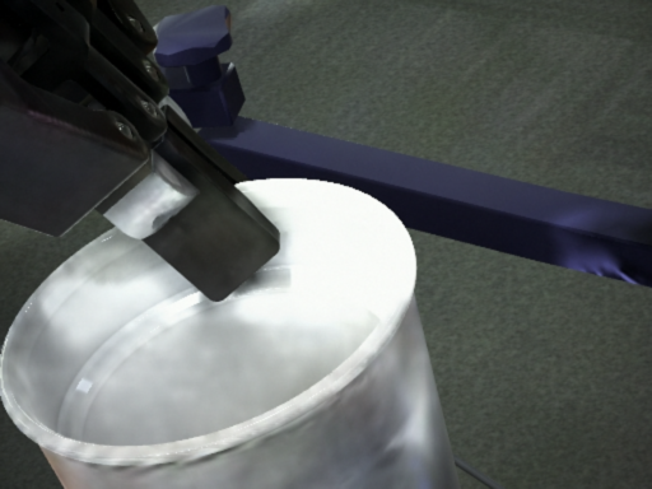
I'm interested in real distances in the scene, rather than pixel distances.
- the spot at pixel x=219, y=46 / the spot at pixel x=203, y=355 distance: 41 centimetres.
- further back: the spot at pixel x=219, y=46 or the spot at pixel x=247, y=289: The spot at pixel x=219, y=46.
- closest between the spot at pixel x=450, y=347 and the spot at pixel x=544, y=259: The spot at pixel x=544, y=259.
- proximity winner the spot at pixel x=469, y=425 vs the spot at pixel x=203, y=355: The spot at pixel x=203, y=355.
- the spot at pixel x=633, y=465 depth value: 229 centimetres.
